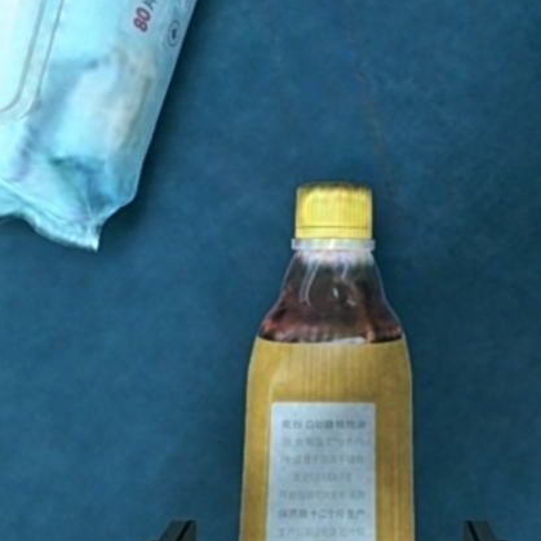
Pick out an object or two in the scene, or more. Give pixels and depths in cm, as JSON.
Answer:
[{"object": "yellow tea bottle", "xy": [304, 449], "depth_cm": 14.2}]

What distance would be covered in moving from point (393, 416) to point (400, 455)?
0.013m

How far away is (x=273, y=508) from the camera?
0.477 feet

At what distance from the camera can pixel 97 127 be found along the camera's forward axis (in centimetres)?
16.7

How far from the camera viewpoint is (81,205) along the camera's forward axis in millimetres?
175

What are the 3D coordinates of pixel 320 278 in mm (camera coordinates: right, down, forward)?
(20, 1, 148)

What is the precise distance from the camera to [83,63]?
15.4 centimetres

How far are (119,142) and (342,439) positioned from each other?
0.141 m

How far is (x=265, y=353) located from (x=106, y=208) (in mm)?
93

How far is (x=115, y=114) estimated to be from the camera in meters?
0.169

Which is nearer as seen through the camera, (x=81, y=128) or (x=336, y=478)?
(x=336, y=478)

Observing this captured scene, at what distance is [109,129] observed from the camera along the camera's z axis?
17.0 cm

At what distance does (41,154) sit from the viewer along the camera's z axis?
6.23 inches

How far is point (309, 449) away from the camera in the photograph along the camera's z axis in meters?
0.142

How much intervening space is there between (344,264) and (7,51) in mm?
136

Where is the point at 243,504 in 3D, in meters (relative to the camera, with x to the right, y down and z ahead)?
(-0.005, 0.072, 0.152)
